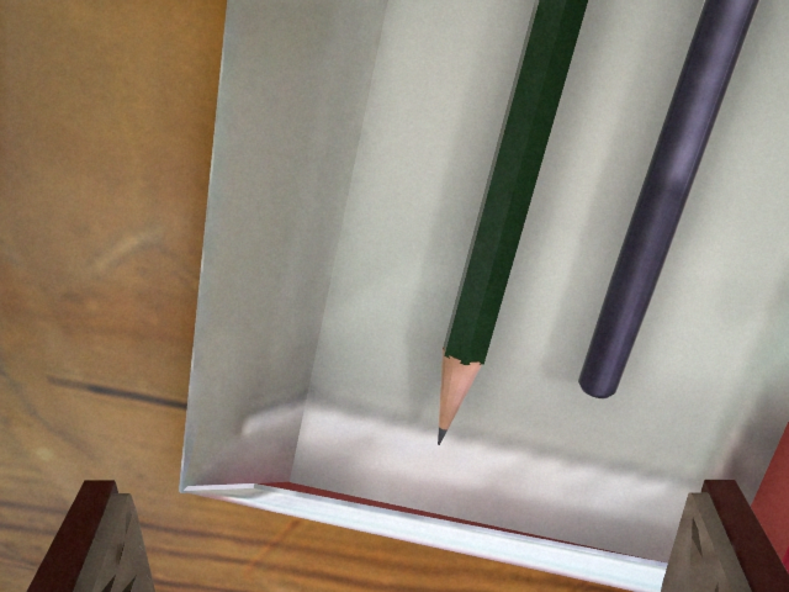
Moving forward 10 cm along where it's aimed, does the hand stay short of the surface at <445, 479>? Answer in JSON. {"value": false}
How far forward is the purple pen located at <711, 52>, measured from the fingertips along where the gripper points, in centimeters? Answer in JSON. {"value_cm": 4.9}
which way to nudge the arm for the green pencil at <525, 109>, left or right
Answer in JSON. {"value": "right"}
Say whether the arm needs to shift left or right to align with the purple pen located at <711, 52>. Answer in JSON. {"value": "right"}
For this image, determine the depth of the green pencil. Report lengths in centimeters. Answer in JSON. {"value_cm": 11.8}
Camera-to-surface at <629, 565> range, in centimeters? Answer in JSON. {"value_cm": 13.6}
